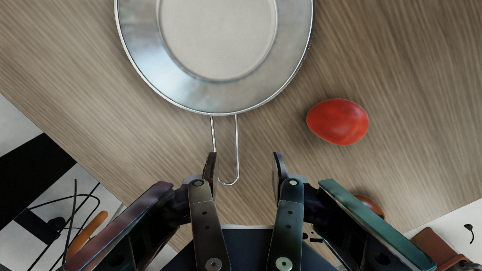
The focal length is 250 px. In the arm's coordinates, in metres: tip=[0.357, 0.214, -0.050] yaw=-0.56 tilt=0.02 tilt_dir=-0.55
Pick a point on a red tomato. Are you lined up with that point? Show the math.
Red tomato: pixel (350, 117)
Spot straight below the gripper: (242, 136)
Gap right in the picture ~ 0.081 m
Gap up in the picture ~ 0.032 m
Picture right, in the arm's axes = (cos(yaw), sin(yaw)) = (cos(-0.56), sin(-0.56)) = (0.847, -0.531)
Picture up, in the arm's axes = (-sin(yaw), cos(yaw)) = (0.531, 0.847)
Move = gap right * picture right + gap up * picture up = 0.081 * (0.847, -0.531) + 0.032 * (0.531, 0.847) = (0.086, -0.016) m
Goal = tip + move = (0.357, 0.214) + (0.086, -0.016) = (0.443, 0.198) m
Length of the move = sqrt(0.086**2 + (-0.016)**2) = 0.087 m
Lined up (within 0.02 m)? 0.087 >= 0.02, so no
